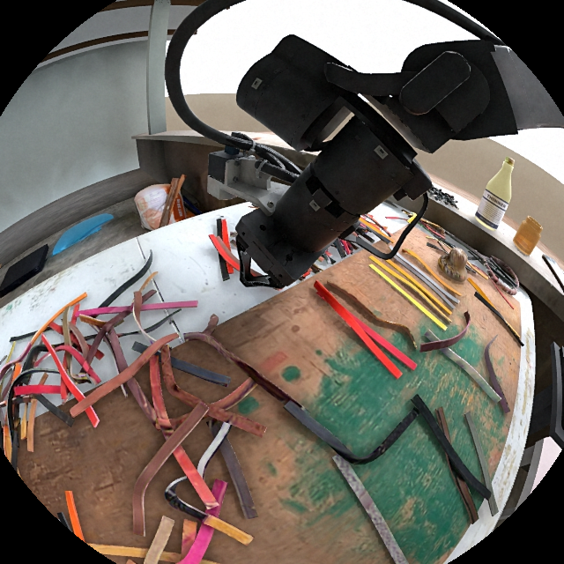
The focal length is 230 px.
range to the curved dark purple strip seen at (494, 382) ... 0.160 meters
range to the point at (486, 430) ... 0.124 meters
the grey strip seen at (467, 417) distance to camera ... 0.138 meters
front-most of the bent charcoal strip seen at (319, 428), the point at (280, 381) ... the bent charcoal strip seen at (319, 428)
depth of the point at (391, 314) ... 0.240 meters
